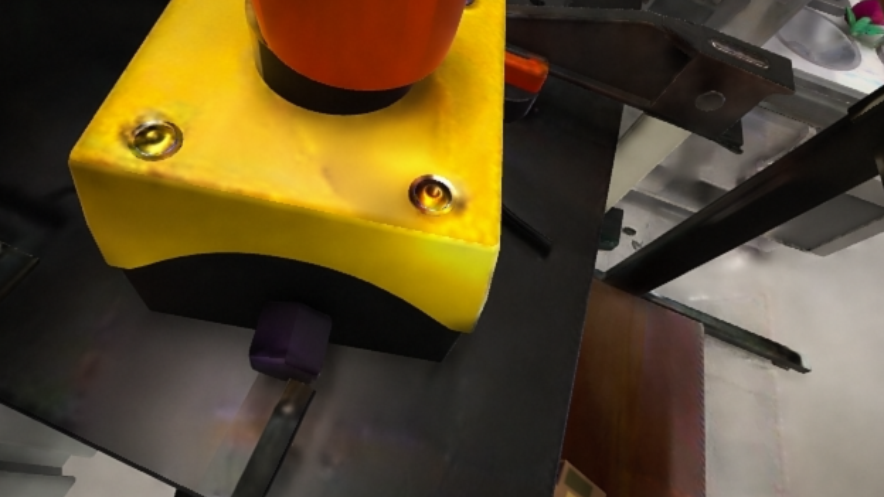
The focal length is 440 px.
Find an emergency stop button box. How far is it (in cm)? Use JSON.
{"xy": [329, 118], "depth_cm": 7.7}
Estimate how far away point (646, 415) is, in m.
0.784
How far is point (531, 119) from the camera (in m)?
0.168
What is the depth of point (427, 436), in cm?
10.8
